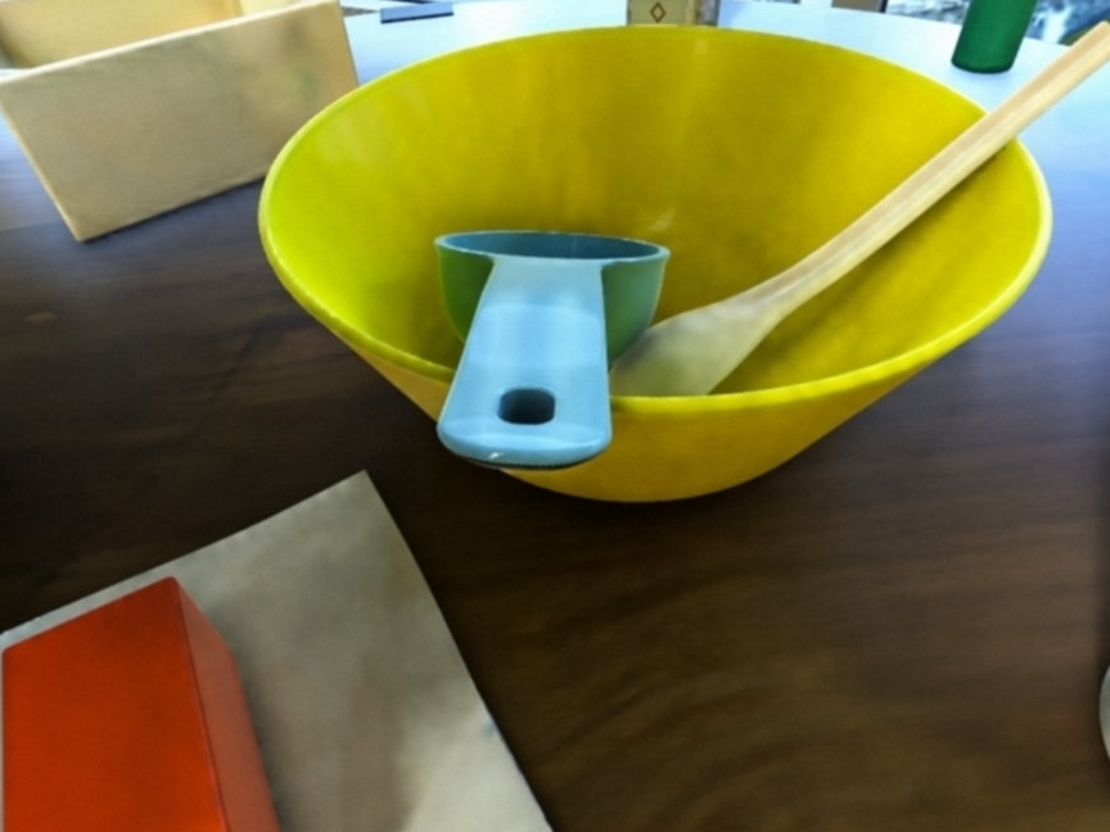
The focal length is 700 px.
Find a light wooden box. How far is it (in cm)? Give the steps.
Pixel: (161, 60)
Opposite edges: (7, 126), (350, 45)
Size in pixels = sqrt((350 - 7)**2 + (126 - 45)**2) = 352 px
Actual size ~ 13.1 cm
Distance = focal length * actual size / size in pixels = 700 * 13.1 / 352 = 26.1 cm
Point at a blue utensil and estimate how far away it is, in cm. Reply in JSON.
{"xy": [515, 292], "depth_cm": 13.2}
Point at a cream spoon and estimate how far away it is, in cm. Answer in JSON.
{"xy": [658, 366], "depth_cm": 17.1}
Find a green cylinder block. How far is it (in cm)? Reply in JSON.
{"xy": [998, 7], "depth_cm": 33.3}
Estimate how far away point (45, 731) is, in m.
0.108
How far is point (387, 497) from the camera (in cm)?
18.2
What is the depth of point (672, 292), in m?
0.230
